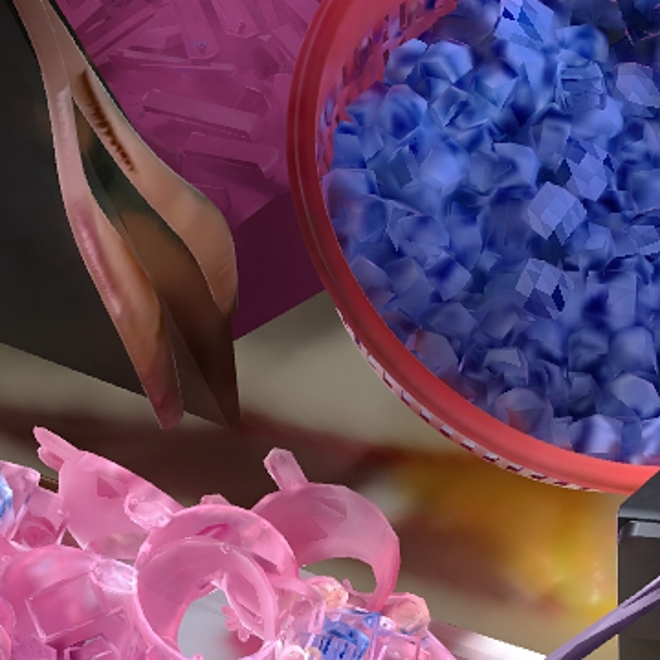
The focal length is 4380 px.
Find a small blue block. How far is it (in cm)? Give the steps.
Position in the image: (550, 204)
Endpoints: (534, 198), (577, 230)
Apparent size = √((577 − 534)² + (230 − 198)²) = 54 px
Actual size ≈ 1.8 cm
Distance = focal length × actual size ÷ apparent size = 4380 × 1.8 ÷ 54 = 146.0 cm
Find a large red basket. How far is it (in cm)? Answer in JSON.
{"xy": [316, 63], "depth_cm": 142.9}
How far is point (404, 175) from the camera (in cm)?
146.4
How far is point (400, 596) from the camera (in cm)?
137.9
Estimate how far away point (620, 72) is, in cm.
148.6
